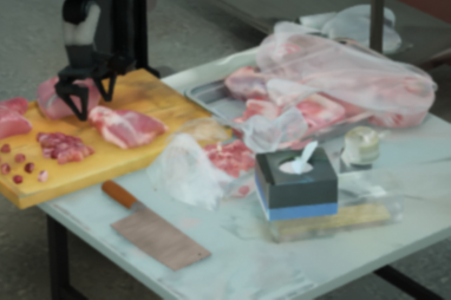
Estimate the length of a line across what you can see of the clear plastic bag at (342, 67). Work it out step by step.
Physical span ≈ 32.7 cm
Endpoints: (259, 69), (415, 66)
Apparent span = √((415 - 259)² + (69 - 66)²) = 156 px
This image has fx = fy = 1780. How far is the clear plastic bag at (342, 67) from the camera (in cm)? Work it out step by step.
Depth = focal length · physical span / apparent span = 1780 · 32.7 / 156 = 373.1 cm
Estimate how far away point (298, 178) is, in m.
3.038
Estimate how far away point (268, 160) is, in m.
3.100
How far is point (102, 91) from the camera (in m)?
3.509
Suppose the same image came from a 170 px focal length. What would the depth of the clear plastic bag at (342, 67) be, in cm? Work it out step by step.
Depth = focal length · physical span / apparent span = 170 · 32.7 / 156 = 35.6 cm
